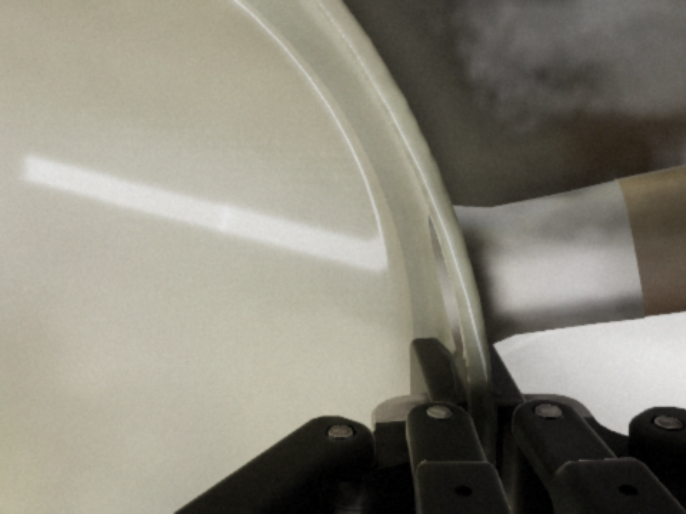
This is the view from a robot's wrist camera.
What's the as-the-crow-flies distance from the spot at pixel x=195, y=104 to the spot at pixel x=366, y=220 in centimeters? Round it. Estimated: 6cm.
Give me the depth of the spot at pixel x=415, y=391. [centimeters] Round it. 16cm or so.
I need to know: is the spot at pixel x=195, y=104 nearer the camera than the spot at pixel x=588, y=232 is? Nope.
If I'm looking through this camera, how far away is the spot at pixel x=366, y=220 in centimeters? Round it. Its depth is about 18cm.
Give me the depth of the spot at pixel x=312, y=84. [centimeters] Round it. It's 17cm away.
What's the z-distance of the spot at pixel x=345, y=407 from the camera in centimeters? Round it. It's 19cm away.
